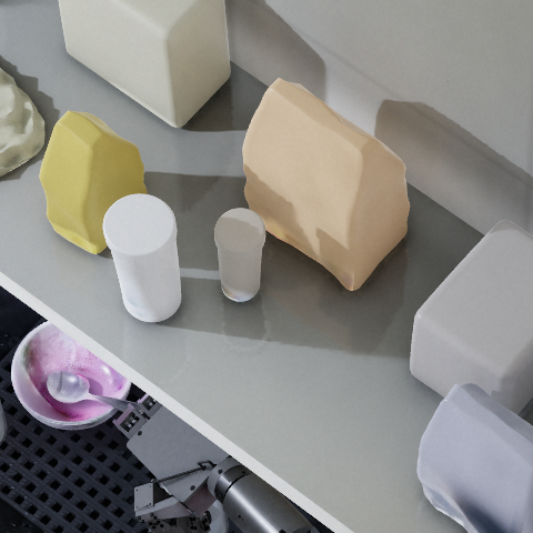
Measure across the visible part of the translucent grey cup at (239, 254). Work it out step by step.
True size ≈ 3.8 cm
Edge pixels: (217, 254), (261, 254)
Size in pixels = 261 - 217 = 44 px
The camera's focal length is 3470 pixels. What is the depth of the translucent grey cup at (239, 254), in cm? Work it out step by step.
Distance from the camera = focal length × true size / size in pixels = 3470 × 3.8 / 44 = 299.7 cm
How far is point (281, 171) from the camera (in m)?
2.985
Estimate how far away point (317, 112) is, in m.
2.938
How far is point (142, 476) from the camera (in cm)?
357.8
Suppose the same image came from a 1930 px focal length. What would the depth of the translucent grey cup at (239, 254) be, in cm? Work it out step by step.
Distance from the camera = focal length × true size / size in pixels = 1930 × 3.8 / 44 = 166.7 cm
